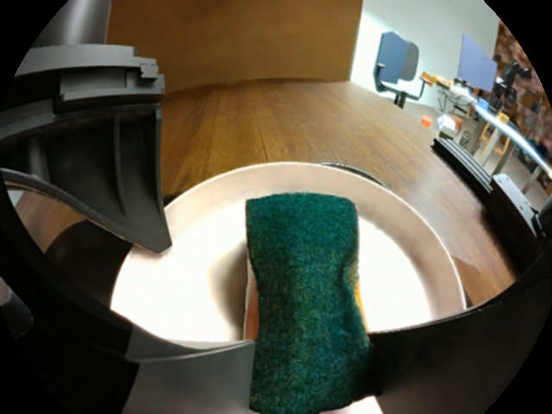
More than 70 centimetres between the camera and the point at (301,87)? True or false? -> False
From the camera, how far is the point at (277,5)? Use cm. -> 28.9 centimetres
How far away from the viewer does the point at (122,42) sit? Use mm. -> 258 millimetres
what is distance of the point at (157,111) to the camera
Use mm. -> 76 millimetres
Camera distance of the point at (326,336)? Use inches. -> 2.3 inches
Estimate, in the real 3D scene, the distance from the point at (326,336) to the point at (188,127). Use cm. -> 27.6 centimetres
